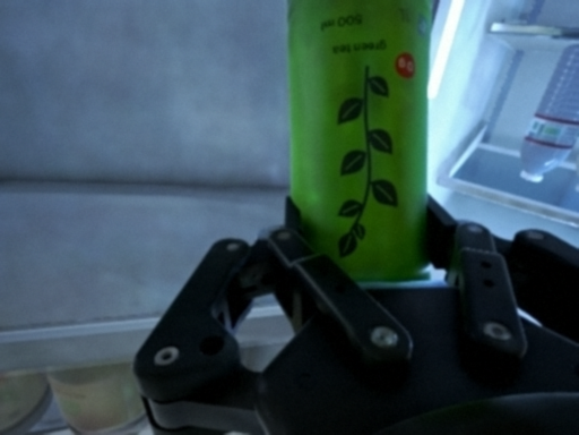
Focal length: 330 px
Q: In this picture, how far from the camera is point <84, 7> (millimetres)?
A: 258 mm
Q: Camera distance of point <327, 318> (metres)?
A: 0.086 m
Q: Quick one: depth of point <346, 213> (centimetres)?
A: 12.9 cm
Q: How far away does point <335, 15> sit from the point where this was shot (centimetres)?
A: 12.8 cm
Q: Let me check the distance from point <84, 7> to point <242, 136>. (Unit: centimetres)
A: 15.8 cm
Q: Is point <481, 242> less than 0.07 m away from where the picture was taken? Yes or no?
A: No
